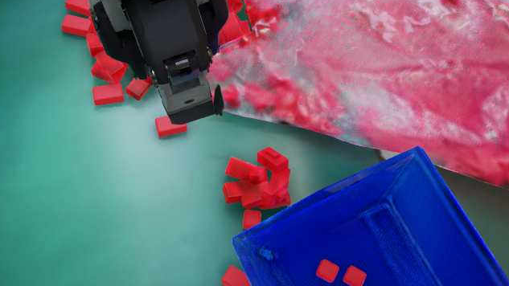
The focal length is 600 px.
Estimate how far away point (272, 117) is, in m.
0.43
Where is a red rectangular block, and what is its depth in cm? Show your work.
Location: (116, 91)
Edges: (93, 96), (122, 92)
Span in the image = sqrt((122 - 93)^2 + (96 - 92)^2) = 29 px
Real span: about 2.1 cm
Distance = focal length * real span / span in the image = 600 * 2.1 / 29 = 43.4 cm
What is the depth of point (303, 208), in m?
0.35
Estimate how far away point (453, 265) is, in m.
0.37
